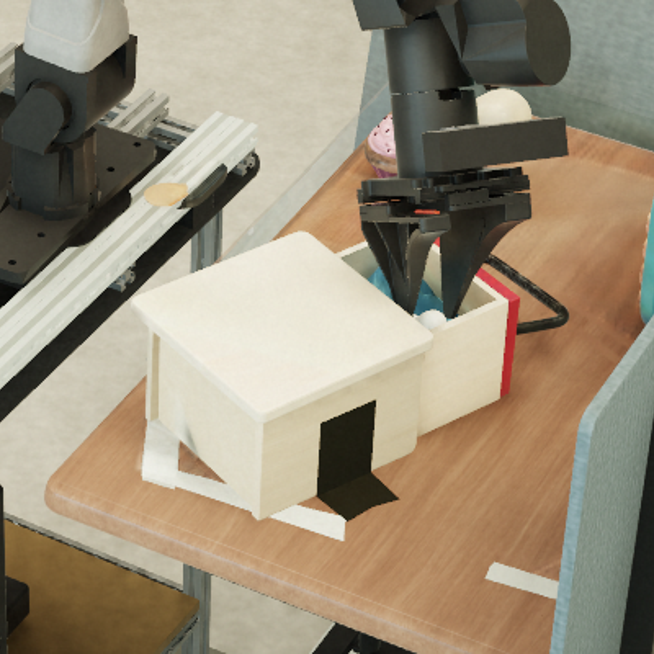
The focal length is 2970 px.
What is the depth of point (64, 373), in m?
3.15
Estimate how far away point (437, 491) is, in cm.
199.2
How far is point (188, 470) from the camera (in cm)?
200.1
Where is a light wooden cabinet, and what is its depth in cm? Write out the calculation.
Position in the image: (293, 327)
Edge pixels: (181, 278), (386, 464)
Size in pixels = √((386 − 181)² + (464 − 278)²) = 277 px
Actual size ≈ 18.7 cm
Depth = focal length × actual size ÷ size in pixels = 2970 × 18.7 ÷ 277 = 200.5 cm
